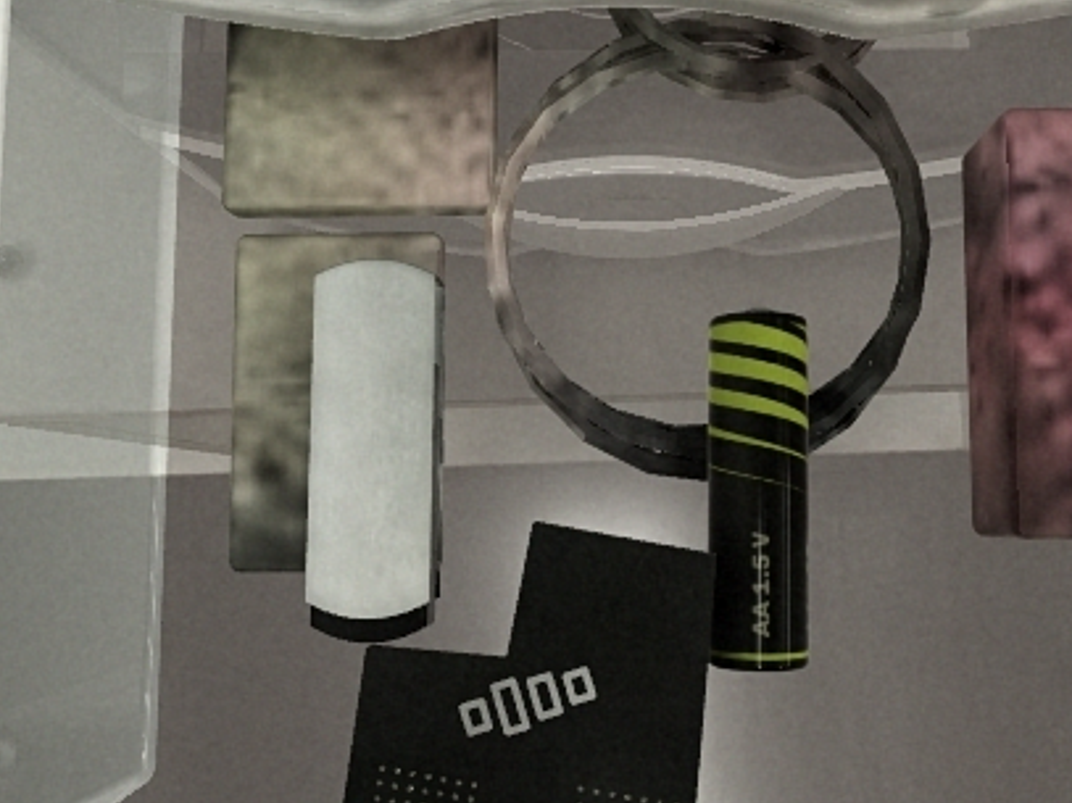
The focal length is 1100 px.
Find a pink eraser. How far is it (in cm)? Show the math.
Location: (1060, 396)
Edge pixels: (1043, 108), (1055, 539)
Apparent size = √((1055 − 1043)² + (539 − 108)²) = 431 px
Physical size ≈ 5.9 cm
Distance from the camera = focal length × physical size / apparent size = 1100 × 5.9 / 431 = 15.1 cm
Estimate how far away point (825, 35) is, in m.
0.169
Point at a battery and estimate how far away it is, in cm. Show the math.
Location: (773, 614)
Edge pixels: (758, 308), (758, 671)
Apparent size = 671 − 308 = 363 px
Physical size ≈ 4.9 cm
Distance from the camera = focal length × physical size / apparent size = 1100 × 4.9 / 363 = 14.8 cm
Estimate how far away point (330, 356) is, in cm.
15.6
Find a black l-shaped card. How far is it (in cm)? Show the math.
Location: (622, 651)
Edge pixels: (363, 658), (705, 701)
Apparent size = √((705 − 363)² + (701 − 658)²) = 345 px
Physical size ≈ 4.6 cm
Distance from the camera = focal length × physical size / apparent size = 1100 × 4.6 / 345 = 14.7 cm
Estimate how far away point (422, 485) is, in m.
0.154
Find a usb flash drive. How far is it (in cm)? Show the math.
Location: (367, 398)
Edge pixels: (370, 642), (382, 258)
Apparent size = √((382 − 370)² + (642 − 258)²) = 384 px
Physical size ≈ 5.4 cm
Distance from the camera = focal length × physical size / apparent size = 1100 × 5.4 / 384 = 15.5 cm
